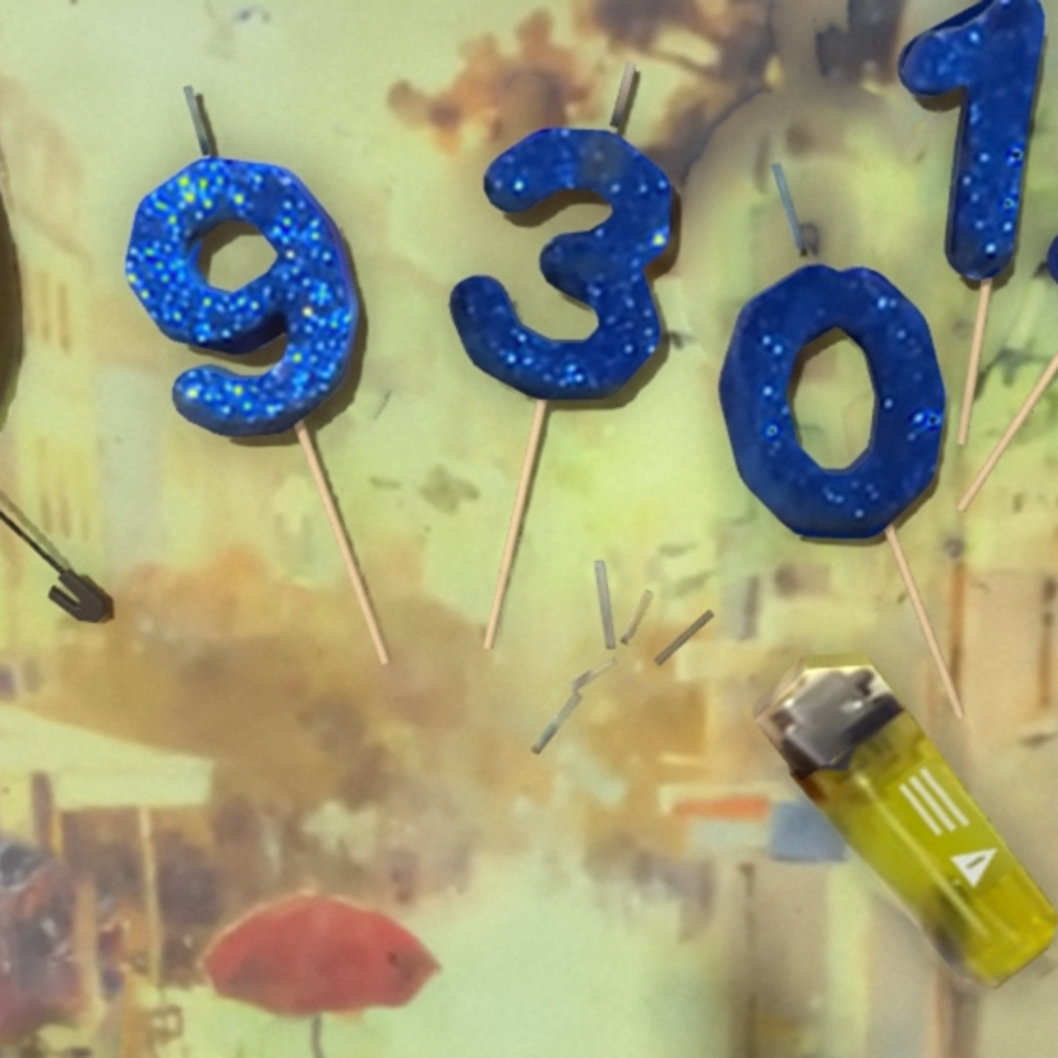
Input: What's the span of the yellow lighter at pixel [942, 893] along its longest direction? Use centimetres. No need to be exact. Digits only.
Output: 8
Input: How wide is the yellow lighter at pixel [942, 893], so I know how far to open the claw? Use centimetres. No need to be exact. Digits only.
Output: 3
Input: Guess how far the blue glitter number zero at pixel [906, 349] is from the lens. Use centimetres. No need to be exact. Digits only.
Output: 32
